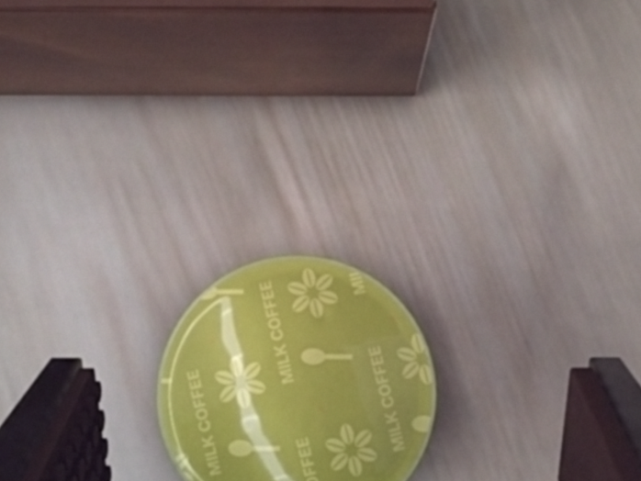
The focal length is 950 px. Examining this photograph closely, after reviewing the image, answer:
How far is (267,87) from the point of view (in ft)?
0.726

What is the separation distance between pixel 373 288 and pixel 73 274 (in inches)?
3.05

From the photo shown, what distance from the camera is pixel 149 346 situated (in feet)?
0.718

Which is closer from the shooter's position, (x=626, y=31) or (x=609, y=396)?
(x=609, y=396)

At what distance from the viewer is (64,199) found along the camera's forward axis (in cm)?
22.5

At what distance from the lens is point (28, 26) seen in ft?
0.614

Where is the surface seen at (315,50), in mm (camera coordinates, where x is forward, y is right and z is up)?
(198, -1, 39)

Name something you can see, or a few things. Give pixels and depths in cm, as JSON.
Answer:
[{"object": "green topped coffee capsule", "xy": [256, 377], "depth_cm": 18.0}]

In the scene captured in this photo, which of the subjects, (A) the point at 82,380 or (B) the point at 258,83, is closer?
(A) the point at 82,380

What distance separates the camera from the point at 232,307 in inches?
7.25

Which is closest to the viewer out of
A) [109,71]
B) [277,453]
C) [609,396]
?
[609,396]

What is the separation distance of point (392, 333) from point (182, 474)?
48 millimetres

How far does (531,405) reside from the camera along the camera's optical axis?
21.5cm

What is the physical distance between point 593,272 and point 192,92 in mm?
103

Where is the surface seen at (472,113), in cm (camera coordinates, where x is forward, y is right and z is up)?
(22.7, 3.6, 3.0)

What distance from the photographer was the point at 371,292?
18.5 cm

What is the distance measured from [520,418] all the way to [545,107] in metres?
0.074

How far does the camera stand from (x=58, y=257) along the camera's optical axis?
223 millimetres
